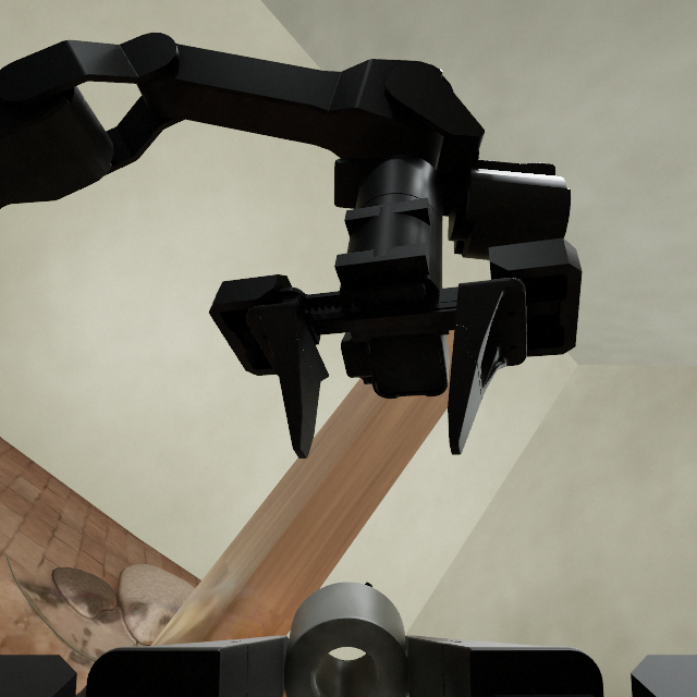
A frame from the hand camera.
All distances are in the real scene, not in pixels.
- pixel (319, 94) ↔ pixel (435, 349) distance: 0.192 metres
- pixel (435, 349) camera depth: 0.313 metres
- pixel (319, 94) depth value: 0.351 metres
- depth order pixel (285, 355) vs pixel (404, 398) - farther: pixel (404, 398)
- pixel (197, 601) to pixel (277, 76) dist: 1.624 metres
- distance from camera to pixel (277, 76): 0.357 metres
